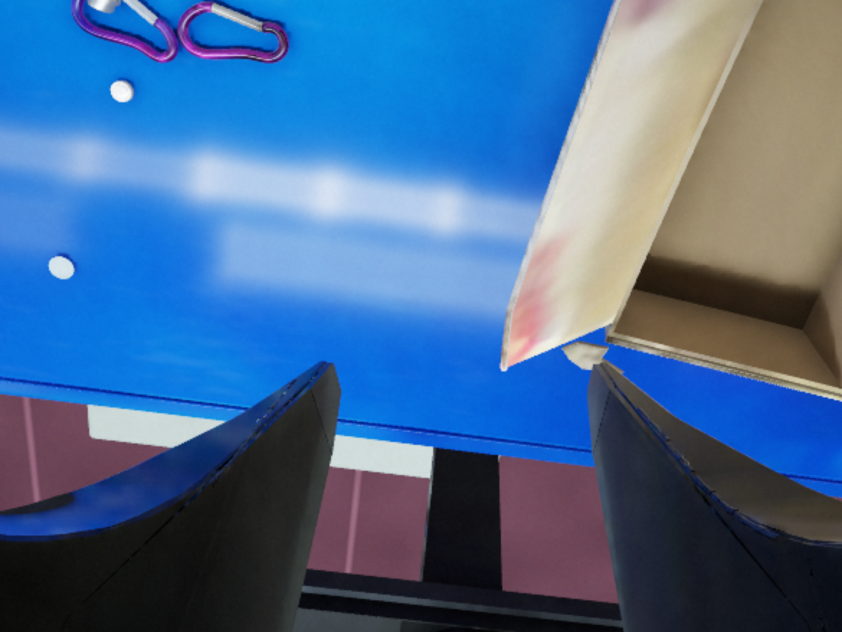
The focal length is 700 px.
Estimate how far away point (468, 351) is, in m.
0.362
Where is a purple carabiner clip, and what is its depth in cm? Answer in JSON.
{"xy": [205, 9], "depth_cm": 29.4}
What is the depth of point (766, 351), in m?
0.313
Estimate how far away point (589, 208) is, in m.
0.241
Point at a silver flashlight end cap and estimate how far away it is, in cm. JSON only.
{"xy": [107, 5], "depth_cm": 28.8}
